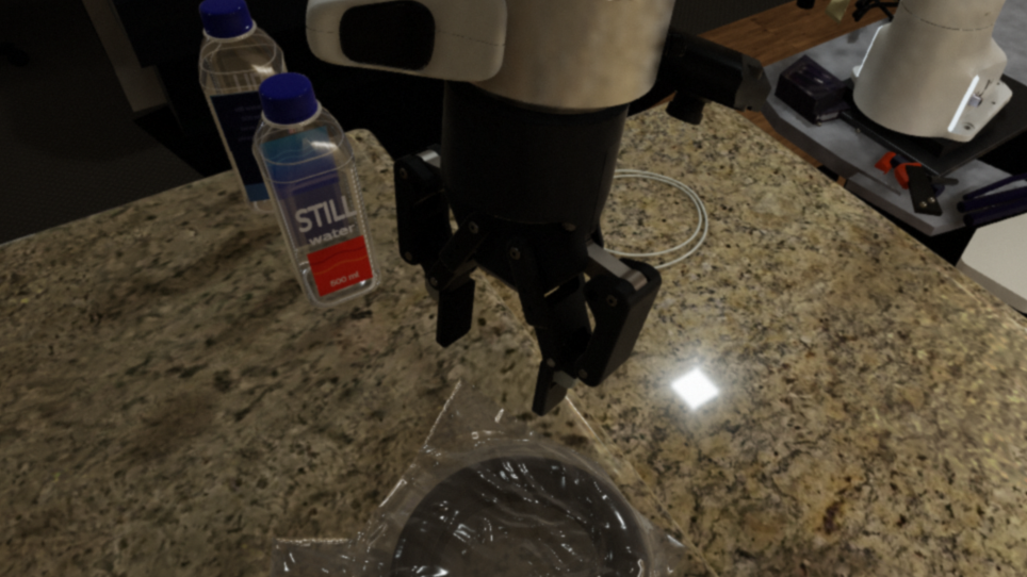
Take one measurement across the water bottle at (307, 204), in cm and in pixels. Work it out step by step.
Physical size ~ 5.9 cm
Endpoints: (275, 216), (361, 186)
Apparent size = sqrt((361 - 275)**2 + (216 - 186)**2) = 91 px
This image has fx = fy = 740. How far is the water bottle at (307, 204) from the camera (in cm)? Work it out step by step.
Distance from the camera = focal length * physical size / apparent size = 740 * 5.9 / 91 = 48.0 cm
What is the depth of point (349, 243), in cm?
52.4
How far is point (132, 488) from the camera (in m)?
0.46
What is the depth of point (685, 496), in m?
0.59
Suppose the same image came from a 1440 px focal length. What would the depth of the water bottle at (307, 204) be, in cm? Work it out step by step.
Distance from the camera = focal length * physical size / apparent size = 1440 * 5.9 / 91 = 93.4 cm
